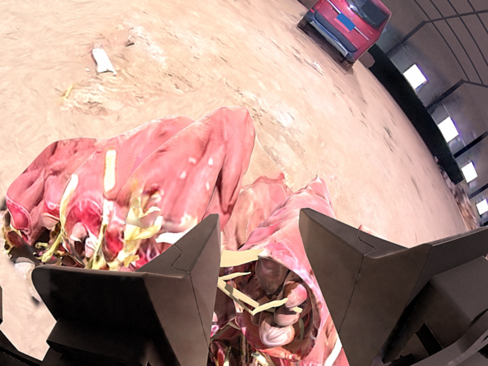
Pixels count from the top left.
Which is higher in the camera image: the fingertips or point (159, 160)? point (159, 160)
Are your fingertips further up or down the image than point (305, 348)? up
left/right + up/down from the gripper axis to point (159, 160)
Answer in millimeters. 102 to the left, 20 down
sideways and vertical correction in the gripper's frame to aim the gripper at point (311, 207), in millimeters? 85 to the right, 76 down
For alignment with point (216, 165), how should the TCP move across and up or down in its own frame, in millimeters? 31 to the left, 29 down
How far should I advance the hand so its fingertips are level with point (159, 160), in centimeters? 18.9
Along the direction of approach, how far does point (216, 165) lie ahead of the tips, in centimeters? 19.4
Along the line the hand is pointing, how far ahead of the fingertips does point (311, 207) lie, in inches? 6.4
